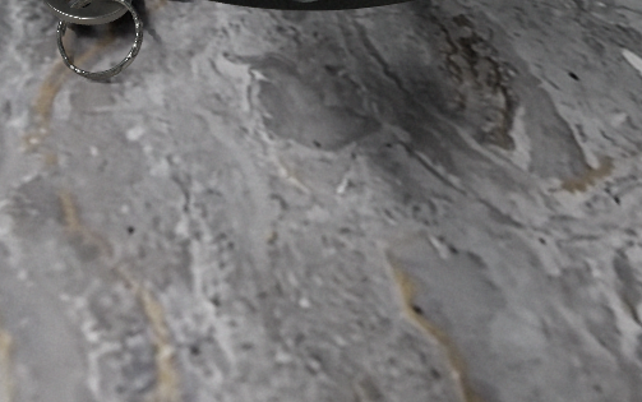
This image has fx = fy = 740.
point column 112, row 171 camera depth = 142 millimeters
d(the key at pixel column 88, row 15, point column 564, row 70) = 104 millimeters
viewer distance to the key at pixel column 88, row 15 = 155 millimeters
